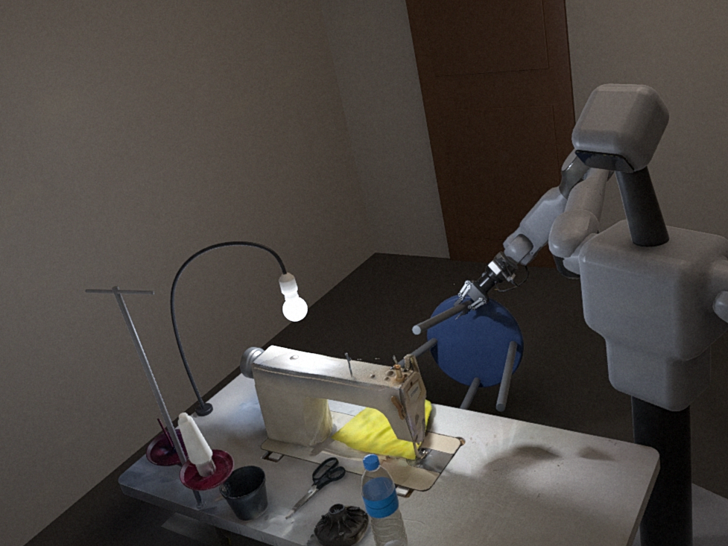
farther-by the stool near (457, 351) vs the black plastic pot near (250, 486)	0.72 metres
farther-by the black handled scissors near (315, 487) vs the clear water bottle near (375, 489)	0.30 metres
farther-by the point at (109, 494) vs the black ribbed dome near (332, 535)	1.60 metres
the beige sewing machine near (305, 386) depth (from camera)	1.72 metres
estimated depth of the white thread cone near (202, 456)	1.58 metres
